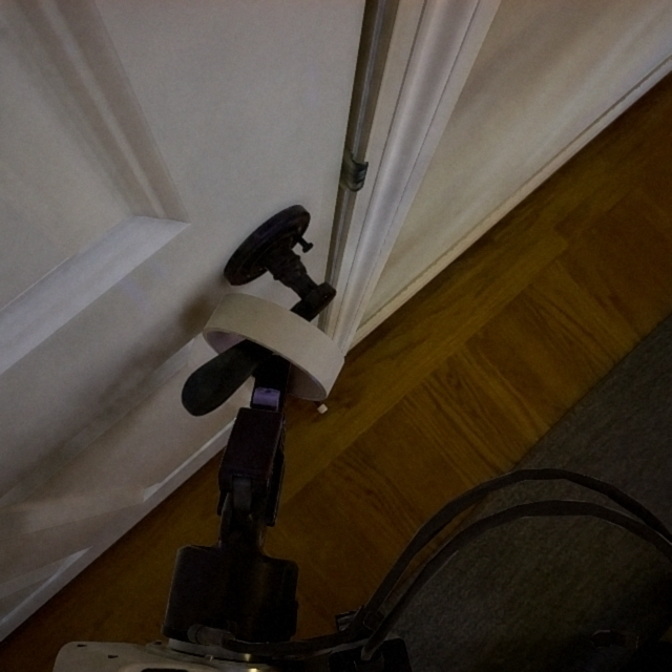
I'd like the distance from the camera to the spot at (586, 564). -> 126.7 centimetres
Figure out the depth difference between the spot at (618, 189) and the closer spot at (81, 393) -> 103.7 centimetres
how far between the spot at (618, 189) and the spot at (586, 564) -> 77.7 centimetres
Compute the depth of the spot at (76, 563) in camera coordinates. -> 104.7 centimetres
Estimate the camera's range to the spot at (482, 339). -> 134.5 centimetres
What's the distance between the spot at (81, 393) and the spot at (76, 563)? -> 78.1 centimetres
Tell me the distance between the camera and the spot at (163, 421). -> 63.1 centimetres
